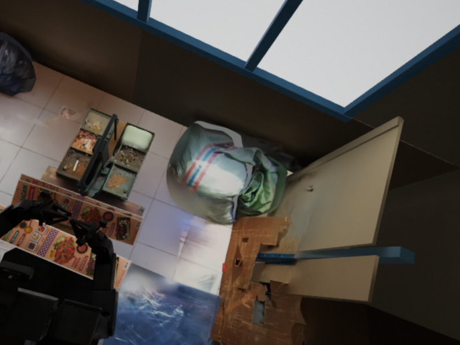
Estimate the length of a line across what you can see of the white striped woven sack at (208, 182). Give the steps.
Physical span: about 62.5 cm
Endpoints: (190, 212), (240, 135)
Span in the image = sqrt((240 - 190)^2 + (212 - 135)^2) = 92 px
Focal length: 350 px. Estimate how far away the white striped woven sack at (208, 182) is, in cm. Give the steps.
Distance from the camera = focal length * physical span / span in the image = 350 * 62.5 / 92 = 237.8 cm
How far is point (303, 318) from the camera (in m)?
1.679
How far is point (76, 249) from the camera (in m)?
1.525
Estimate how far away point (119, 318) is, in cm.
203.4
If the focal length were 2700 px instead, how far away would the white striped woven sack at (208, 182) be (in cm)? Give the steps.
Distance from the camera = focal length * physical span / span in the image = 2700 * 62.5 / 92 = 1834.2 cm
